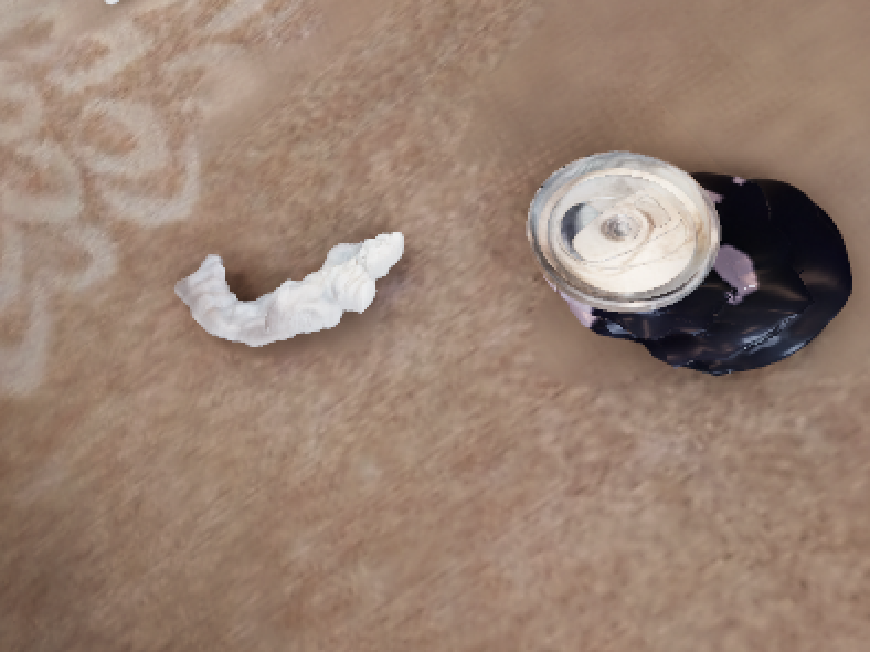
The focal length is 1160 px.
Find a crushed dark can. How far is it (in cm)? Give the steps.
Pixel: (665, 257)
Edges: (527, 235), (847, 297)
Size in the image = √((847 - 527)² + (297 - 235)²) = 326 px
Actual size ≈ 9.5 cm
Depth = focal length × actual size / size in the image = 1160 × 9.5 / 326 = 33.8 cm
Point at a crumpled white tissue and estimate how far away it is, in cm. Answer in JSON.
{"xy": [281, 319], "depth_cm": 41.1}
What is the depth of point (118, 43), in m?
0.54
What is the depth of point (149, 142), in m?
0.50
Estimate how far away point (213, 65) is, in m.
0.50
